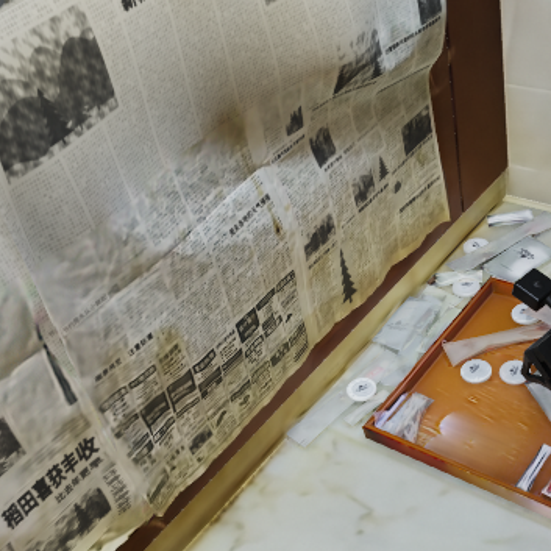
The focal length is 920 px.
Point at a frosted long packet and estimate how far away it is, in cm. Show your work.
Location: (472, 350)
Edges: (446, 355), (544, 323)
Apparent size = √((544 - 446)² + (355 - 323)²) = 103 px
Real size ≈ 15.3 cm
Distance from the camera = focal length × real size / apparent size = 920 × 15.3 / 103 = 136.7 cm
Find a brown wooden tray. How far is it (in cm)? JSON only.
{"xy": [458, 426], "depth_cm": 123.2}
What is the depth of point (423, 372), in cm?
131.5
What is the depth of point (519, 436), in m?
1.201
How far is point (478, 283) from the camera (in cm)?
144.1
